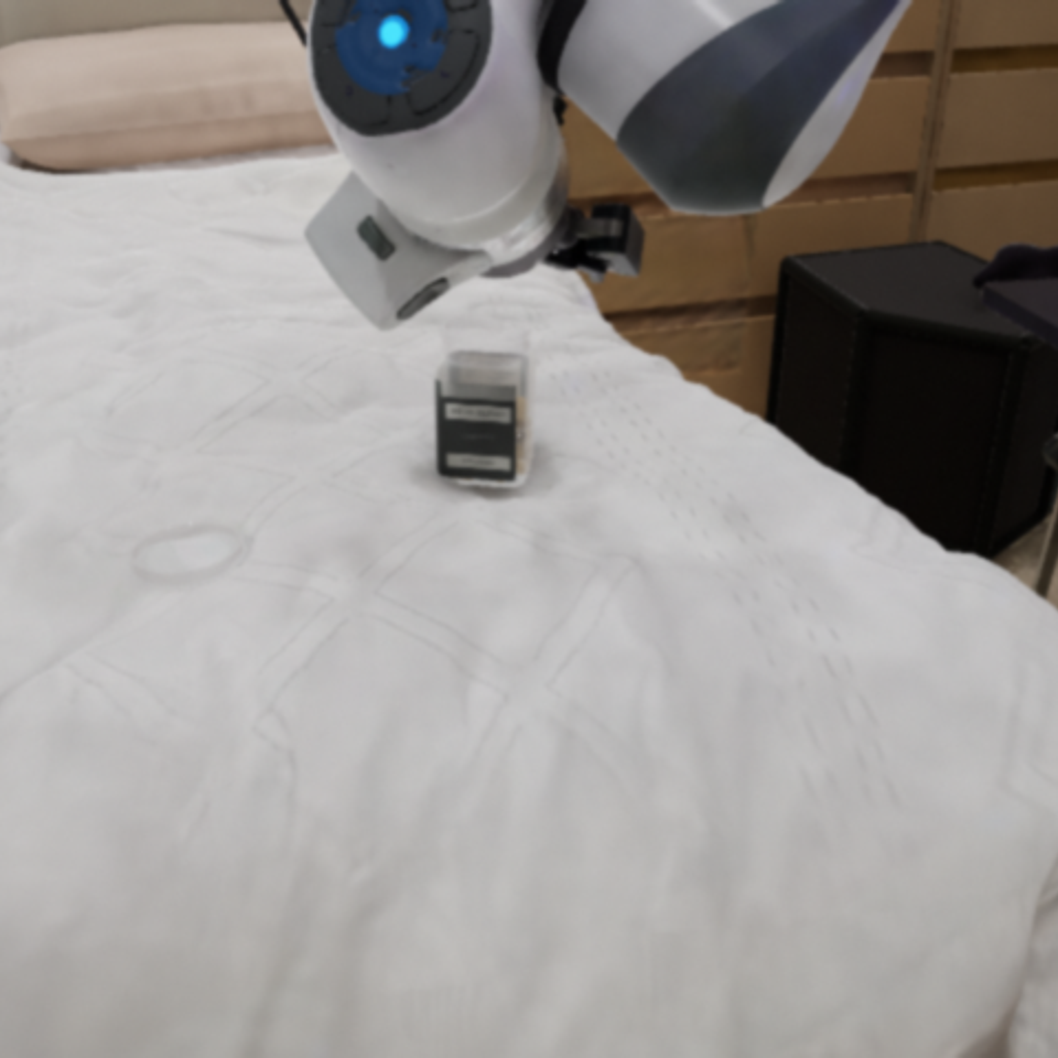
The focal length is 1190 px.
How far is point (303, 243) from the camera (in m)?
1.349
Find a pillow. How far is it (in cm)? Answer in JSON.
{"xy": [42, 115], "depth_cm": 174.7}
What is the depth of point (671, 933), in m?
0.582
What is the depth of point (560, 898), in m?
0.568
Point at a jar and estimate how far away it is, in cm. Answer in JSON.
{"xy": [492, 358], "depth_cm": 81.6}
